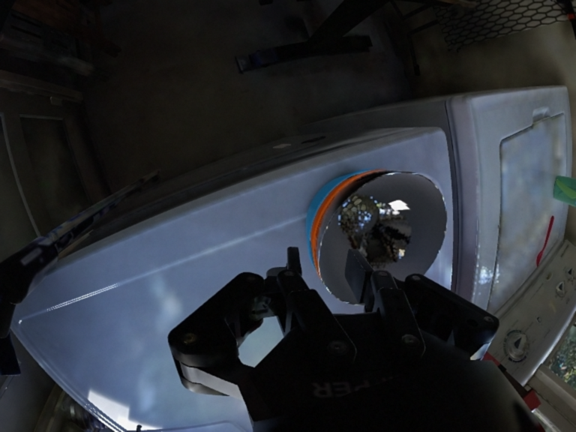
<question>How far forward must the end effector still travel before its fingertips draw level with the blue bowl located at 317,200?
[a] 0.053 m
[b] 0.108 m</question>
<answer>[a]</answer>
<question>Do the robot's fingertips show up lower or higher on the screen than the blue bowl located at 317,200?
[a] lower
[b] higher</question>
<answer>[a]</answer>
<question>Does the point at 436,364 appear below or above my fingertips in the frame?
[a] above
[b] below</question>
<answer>[b]</answer>
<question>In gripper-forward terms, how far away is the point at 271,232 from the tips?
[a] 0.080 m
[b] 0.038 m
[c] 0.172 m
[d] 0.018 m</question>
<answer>[a]</answer>
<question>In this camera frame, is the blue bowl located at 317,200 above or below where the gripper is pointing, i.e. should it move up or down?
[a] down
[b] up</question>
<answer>[b]</answer>
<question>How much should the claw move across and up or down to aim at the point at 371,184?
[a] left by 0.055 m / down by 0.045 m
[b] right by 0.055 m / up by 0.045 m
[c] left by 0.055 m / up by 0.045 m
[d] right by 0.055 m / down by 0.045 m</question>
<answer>[b]</answer>
